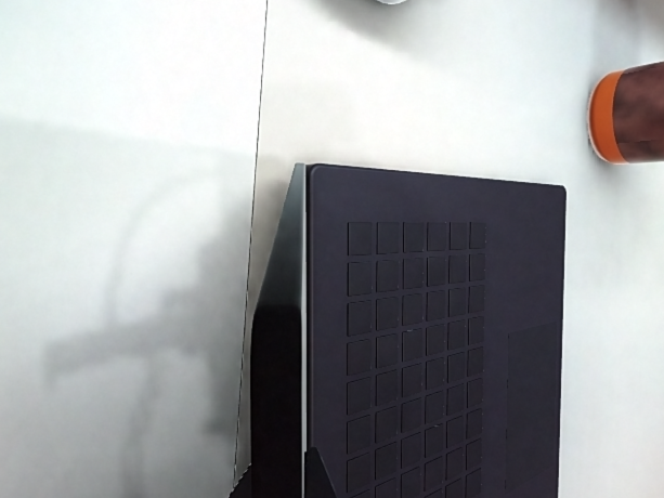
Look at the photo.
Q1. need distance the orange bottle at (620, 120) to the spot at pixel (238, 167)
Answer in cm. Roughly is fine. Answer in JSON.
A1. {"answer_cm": 36}

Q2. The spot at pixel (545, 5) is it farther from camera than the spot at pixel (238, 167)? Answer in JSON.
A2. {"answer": true}

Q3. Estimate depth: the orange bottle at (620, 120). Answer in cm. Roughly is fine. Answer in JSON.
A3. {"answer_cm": 45}

